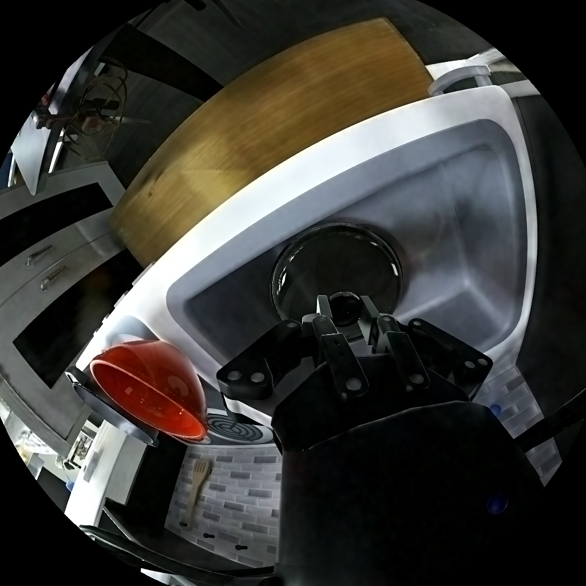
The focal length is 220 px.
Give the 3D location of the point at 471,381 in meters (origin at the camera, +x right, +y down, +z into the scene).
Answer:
(0.086, 0.043, 0.074)

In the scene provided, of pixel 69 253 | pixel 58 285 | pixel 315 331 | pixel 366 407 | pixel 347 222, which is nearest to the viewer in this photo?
pixel 366 407

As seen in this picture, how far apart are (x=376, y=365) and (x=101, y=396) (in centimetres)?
24.1

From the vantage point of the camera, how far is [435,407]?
0.119 feet

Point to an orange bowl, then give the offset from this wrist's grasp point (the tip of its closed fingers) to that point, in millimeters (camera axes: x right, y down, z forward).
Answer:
(174, 400), offset (-111, 54, -62)

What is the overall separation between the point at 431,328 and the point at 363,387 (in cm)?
7.1

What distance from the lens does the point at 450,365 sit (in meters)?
0.10

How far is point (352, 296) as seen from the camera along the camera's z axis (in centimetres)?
15.4

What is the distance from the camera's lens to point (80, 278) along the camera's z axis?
53.5 centimetres

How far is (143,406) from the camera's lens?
16.2 centimetres

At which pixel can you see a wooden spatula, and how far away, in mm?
(204, 468), 276 mm

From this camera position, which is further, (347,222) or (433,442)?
(347,222)

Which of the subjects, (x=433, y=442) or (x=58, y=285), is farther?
(x=58, y=285)

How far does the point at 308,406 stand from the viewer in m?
0.07

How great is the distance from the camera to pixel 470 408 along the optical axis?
3.4 cm

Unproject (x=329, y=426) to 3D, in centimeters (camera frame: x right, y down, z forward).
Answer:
(1.2, 4.3, 6.1)

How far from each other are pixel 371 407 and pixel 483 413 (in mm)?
40

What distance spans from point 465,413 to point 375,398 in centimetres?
4.0

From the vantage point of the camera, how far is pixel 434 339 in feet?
0.34
